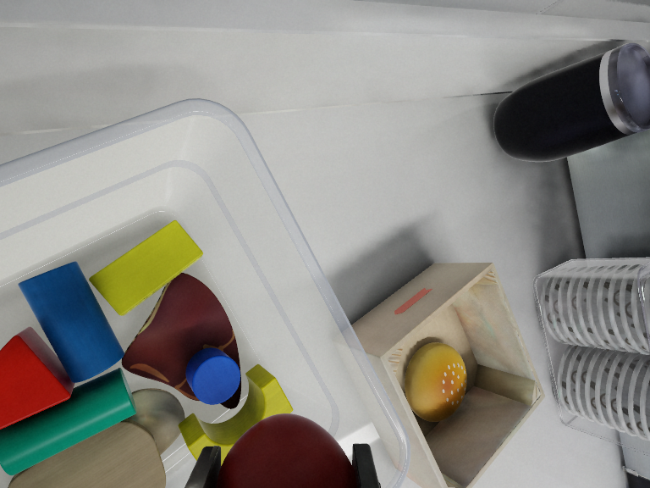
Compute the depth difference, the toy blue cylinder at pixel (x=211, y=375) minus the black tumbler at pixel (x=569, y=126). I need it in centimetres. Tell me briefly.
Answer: Around -12 cm, I think.
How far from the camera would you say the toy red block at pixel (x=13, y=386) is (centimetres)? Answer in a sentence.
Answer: Its depth is about 17 cm.
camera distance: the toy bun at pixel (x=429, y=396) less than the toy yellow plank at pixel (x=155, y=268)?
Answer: no
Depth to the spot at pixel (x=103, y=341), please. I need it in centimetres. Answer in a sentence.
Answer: It's roughly 20 cm from the lens.
